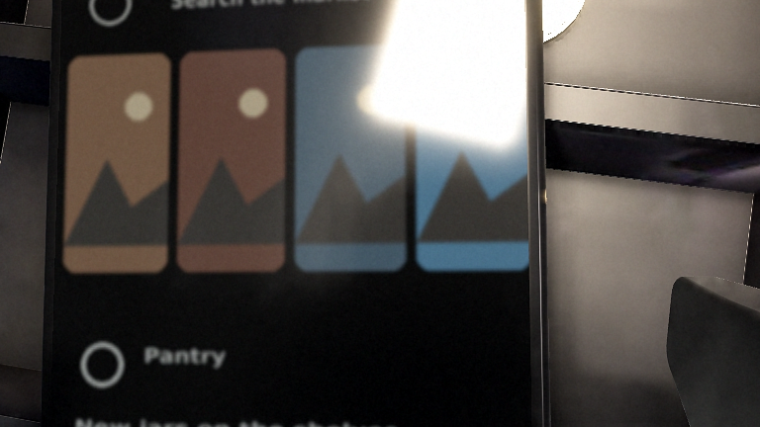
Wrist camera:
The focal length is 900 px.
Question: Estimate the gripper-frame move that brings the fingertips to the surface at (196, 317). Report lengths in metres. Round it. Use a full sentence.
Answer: It's 0.02 metres to the left, 0.01 metres down and 0.02 metres forward.

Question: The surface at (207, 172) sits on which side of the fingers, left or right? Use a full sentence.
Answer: Relative to the end effector, the surface at (207, 172) falls on the left.

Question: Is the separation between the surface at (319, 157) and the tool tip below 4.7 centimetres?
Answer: Yes

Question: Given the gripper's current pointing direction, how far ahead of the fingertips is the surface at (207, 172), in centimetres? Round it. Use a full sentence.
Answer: In the pointing direction, the distance still to close between the jaws and the surface at (207, 172) is 3 centimetres.

